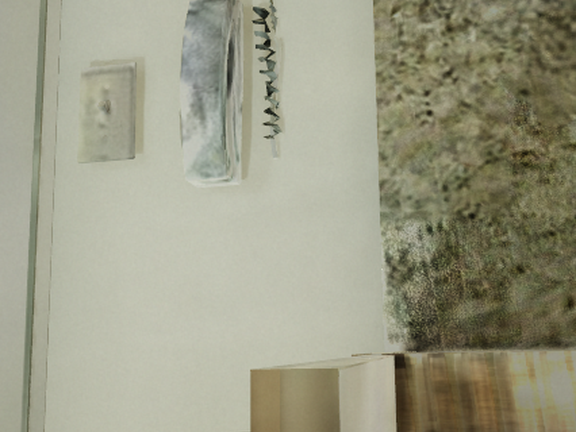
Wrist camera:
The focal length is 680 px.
[INFO] range to the point at <329, 74>: 74.5 cm
[INFO] range to the point at <490, 34>: 68.8 cm
[INFO] range to the point at <272, 274>: 71.9 cm
[INFO] range to the point at <295, 83>: 75.3 cm
[INFO] range to the point at <346, 411>: 14.3 cm
[INFO] range to the point at <257, 72>: 76.7 cm
